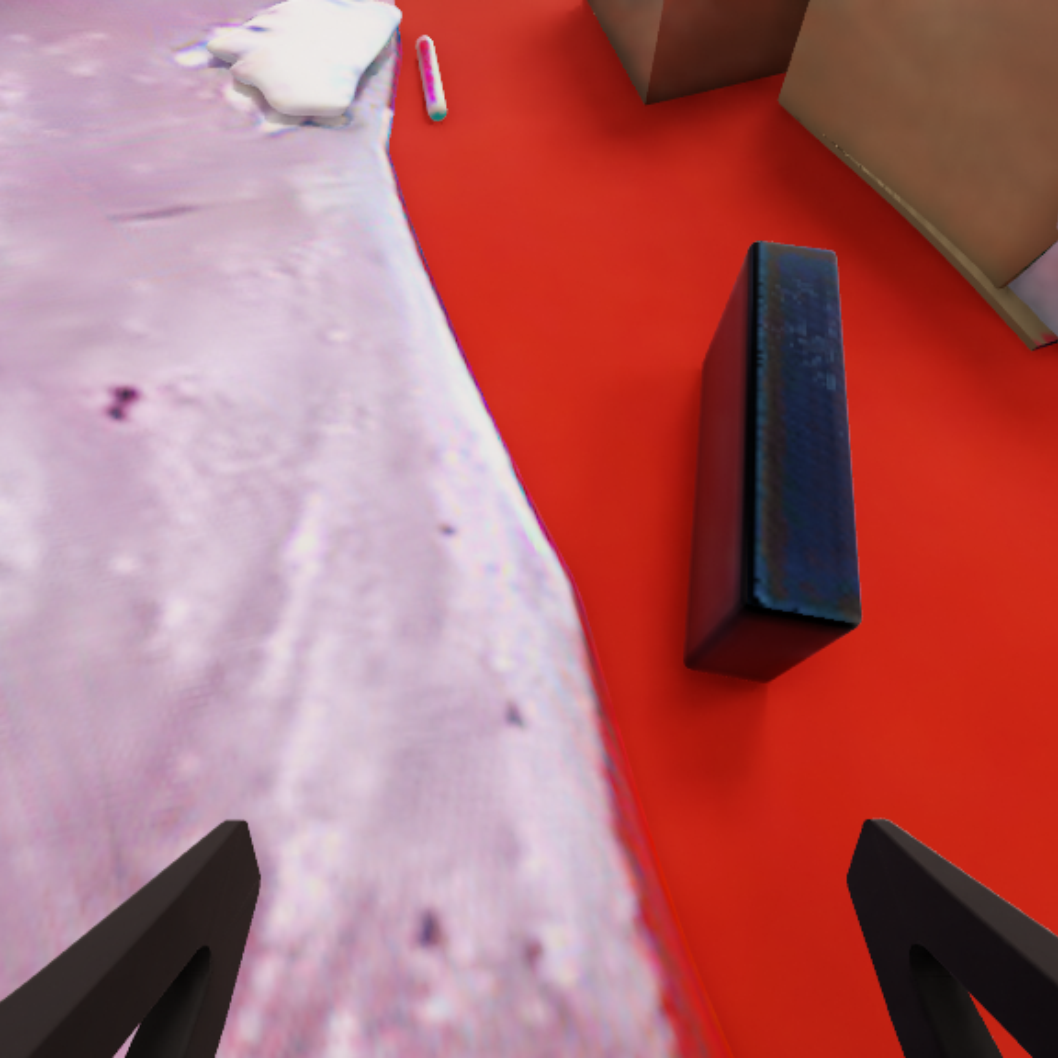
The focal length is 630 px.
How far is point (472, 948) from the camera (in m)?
0.193
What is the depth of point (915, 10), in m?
0.313
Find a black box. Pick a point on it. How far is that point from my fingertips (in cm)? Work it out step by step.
Where the fingertips would meet: pixel (554, 846), depth ≈ 9.4 cm
Black box: pixel (770, 322), depth ≈ 22.2 cm
Ahead = object depth − fingertip depth = 22.2 − 9.4 = 12.8 cm
Right of the fingertips ≈ 8.4 cm
Down from the fingertips ≈ -12.1 cm
Distance = √(ahead² + right² + down²) = √(12.8² + 8.4² + (-12.1)²) = 19.5 cm
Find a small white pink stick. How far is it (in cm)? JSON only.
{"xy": [430, 90], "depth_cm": 38.8}
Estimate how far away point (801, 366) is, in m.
0.213
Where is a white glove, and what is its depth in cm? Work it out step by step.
Position in the image: (329, 57)
Edge pixels: (218, 57), (374, 57)
Size in the image = 374 − 218 = 156 px
Real size ≈ 10.4 cm
Distance = focal length × real size ÷ size in the image = 630 × 10.4 ÷ 156 = 42.0 cm
